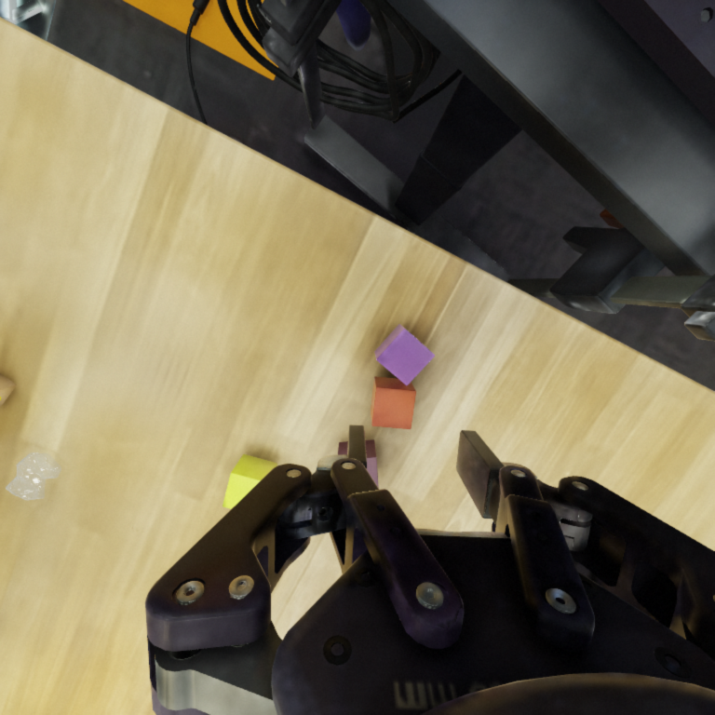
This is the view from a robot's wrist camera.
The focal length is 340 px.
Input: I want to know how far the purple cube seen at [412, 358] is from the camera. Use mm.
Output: It's 208 millimetres away.
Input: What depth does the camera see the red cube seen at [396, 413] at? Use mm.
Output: Depth: 215 millimetres.
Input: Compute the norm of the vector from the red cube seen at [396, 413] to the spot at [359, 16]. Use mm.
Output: It comes to 296 millimetres.
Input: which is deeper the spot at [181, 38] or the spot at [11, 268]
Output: The spot at [181, 38] is the farther one.
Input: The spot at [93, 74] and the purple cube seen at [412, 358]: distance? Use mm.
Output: 246 millimetres
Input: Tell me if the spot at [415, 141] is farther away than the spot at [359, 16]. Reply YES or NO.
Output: YES
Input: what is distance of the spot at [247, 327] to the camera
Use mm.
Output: 228 millimetres from the camera.
